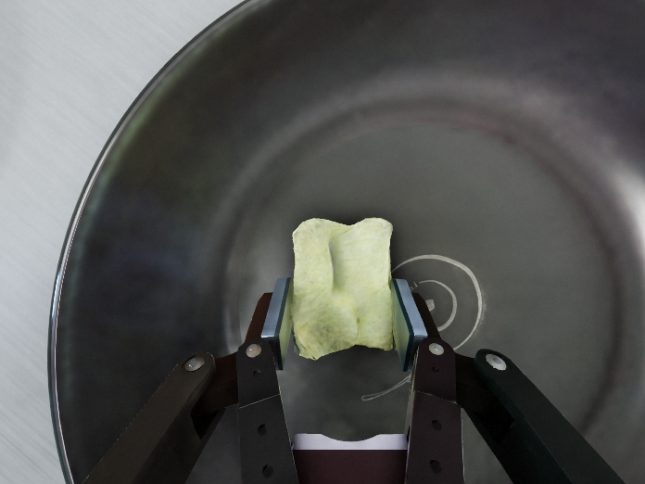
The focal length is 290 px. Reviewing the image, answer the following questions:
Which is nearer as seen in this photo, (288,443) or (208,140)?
(288,443)

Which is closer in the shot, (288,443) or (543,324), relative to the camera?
(288,443)

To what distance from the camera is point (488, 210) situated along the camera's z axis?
158mm

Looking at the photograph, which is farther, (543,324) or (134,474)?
(543,324)

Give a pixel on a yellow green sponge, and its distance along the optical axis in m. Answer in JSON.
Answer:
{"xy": [345, 311], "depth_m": 0.136}

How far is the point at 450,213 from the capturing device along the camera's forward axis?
0.521 ft

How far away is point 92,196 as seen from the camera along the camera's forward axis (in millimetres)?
111

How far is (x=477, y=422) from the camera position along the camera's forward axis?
9.9 centimetres

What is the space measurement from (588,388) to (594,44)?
0.176 metres

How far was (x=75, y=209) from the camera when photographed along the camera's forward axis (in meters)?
0.111

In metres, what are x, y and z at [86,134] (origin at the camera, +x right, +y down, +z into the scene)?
(-0.139, -0.064, 0.172)

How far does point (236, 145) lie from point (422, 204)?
106 mm

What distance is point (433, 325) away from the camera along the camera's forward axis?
11.7 centimetres

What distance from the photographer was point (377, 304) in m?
0.138

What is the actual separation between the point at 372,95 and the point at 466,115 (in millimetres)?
56

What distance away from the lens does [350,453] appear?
75mm

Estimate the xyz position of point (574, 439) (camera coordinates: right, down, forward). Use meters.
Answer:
(0.066, 0.051, 0.074)

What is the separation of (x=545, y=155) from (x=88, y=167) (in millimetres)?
265
